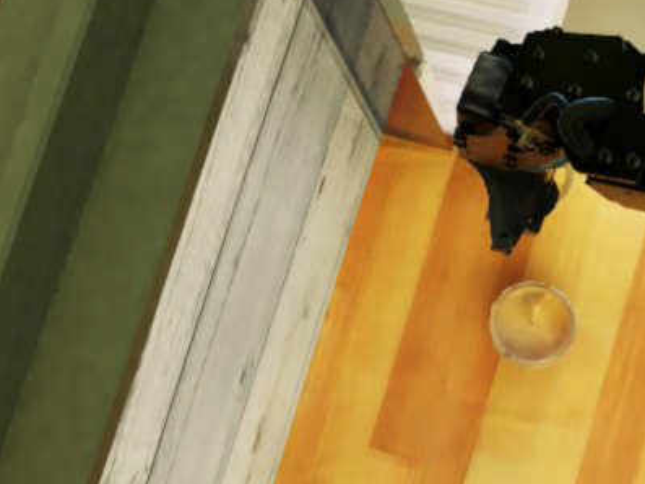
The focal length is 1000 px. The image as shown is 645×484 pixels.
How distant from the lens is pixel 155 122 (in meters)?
0.275

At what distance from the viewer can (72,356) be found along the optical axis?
0.880 feet

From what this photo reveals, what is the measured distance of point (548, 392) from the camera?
59.6 cm

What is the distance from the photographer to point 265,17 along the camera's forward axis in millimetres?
380

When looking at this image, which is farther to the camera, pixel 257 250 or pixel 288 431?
pixel 288 431

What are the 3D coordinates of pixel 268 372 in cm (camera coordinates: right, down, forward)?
(-2.9, 7.0, 53.5)

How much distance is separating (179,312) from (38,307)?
11.9 centimetres

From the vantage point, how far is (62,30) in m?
0.248

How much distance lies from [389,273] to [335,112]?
0.143 m

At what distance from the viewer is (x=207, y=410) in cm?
44.8

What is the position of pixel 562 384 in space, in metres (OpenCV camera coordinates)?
(0.141, 0.083, 0.595)

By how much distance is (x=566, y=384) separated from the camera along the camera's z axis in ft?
1.951

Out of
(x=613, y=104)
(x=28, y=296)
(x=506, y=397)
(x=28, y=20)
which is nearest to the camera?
(x=28, y=296)

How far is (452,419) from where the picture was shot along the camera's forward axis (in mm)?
604

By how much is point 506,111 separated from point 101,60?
171 millimetres

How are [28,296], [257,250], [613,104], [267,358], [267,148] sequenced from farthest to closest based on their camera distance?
[267,358], [257,250], [267,148], [613,104], [28,296]

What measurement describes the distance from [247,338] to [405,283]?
0.169m

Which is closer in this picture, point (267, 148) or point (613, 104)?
point (613, 104)

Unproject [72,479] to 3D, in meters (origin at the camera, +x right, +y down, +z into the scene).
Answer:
(-0.066, 0.063, 0.263)

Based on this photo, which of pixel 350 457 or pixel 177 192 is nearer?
pixel 177 192

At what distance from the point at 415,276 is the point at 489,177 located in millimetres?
145

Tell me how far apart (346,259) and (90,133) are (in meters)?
0.377

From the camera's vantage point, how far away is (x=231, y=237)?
0.415m
